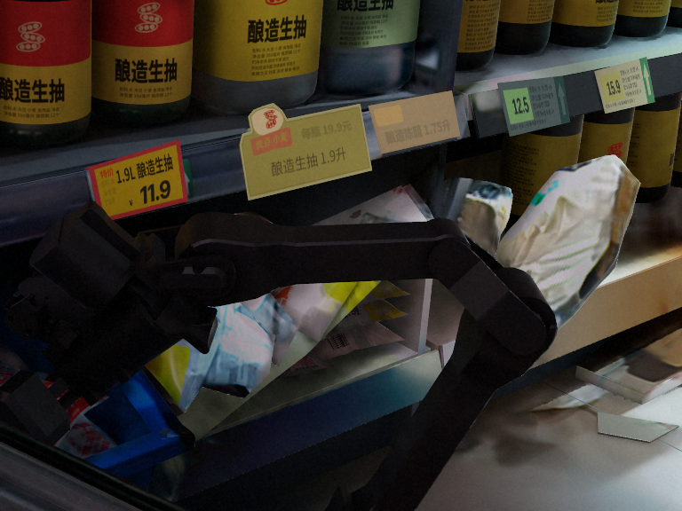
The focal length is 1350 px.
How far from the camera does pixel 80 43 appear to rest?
115.7 centimetres

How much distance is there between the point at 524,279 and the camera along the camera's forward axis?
110.5 cm

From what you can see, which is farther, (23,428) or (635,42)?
(635,42)

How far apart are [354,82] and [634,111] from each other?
706 mm

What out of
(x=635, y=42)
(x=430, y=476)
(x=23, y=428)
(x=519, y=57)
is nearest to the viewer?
(x=23, y=428)

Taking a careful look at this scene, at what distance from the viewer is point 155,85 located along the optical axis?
1.234 meters

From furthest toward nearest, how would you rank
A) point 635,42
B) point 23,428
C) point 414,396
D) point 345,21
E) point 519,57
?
point 635,42, point 519,57, point 414,396, point 345,21, point 23,428

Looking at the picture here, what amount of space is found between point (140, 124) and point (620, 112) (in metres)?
0.880

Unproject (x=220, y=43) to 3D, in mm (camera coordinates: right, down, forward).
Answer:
(-114, -201, 1281)

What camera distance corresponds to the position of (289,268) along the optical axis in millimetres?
1046

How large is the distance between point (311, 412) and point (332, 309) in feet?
0.387

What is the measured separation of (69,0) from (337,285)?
1.340 feet

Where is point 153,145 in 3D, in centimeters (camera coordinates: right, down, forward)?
(-16.7, -9.8, 120.0)

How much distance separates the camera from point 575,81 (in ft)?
5.080

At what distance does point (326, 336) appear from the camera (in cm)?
143.3

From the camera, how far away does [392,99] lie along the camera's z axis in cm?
139.6

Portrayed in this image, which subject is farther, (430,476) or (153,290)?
(430,476)

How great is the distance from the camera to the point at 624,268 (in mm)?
1811

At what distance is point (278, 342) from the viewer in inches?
50.91

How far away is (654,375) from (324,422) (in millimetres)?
560

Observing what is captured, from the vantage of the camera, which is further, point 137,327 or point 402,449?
point 402,449

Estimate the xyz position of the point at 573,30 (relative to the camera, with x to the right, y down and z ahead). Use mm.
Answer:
(286, -278, 1661)

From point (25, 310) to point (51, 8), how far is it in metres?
0.258
